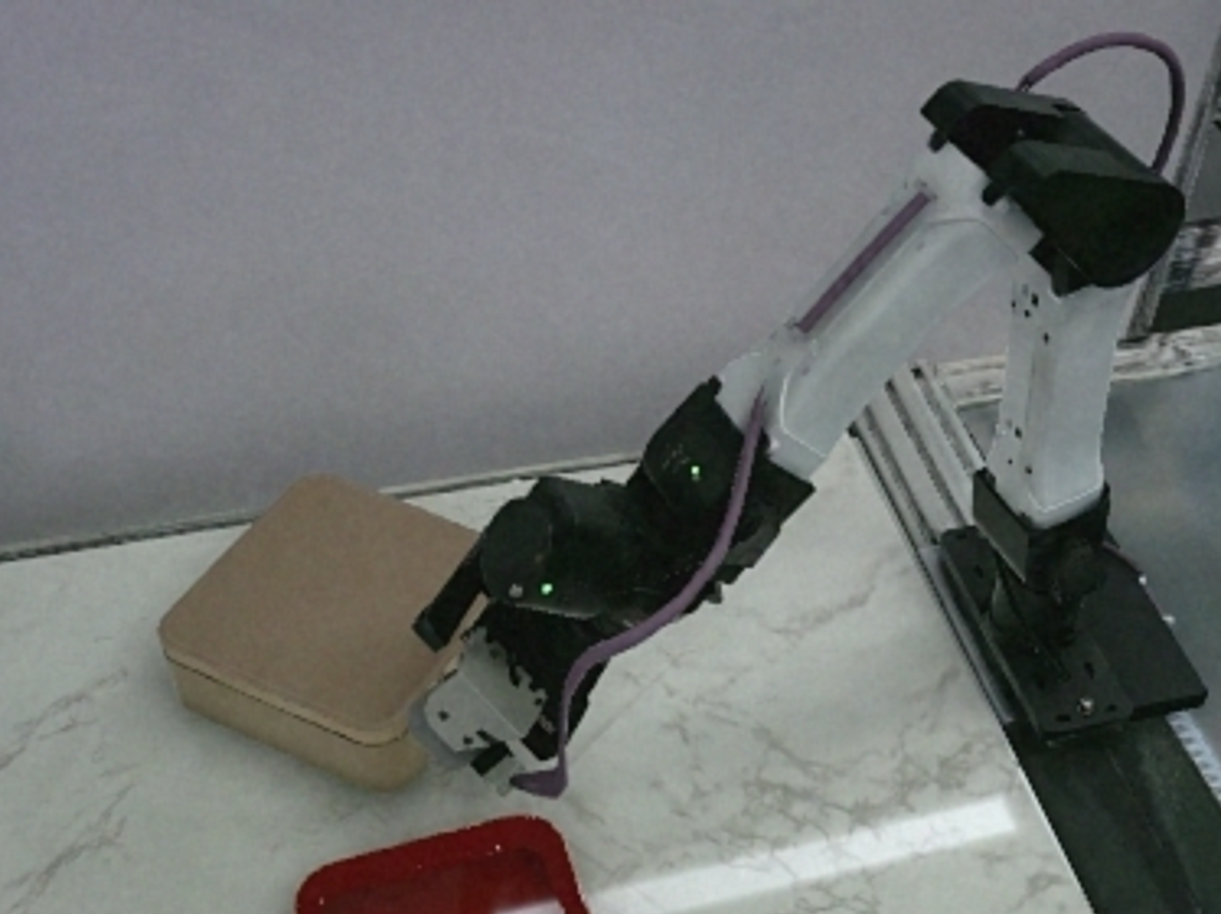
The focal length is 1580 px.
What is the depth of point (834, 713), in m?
1.104
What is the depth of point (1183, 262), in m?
1.477
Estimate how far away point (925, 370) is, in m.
1.354
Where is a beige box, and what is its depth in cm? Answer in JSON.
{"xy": [266, 723], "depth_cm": 103.4}
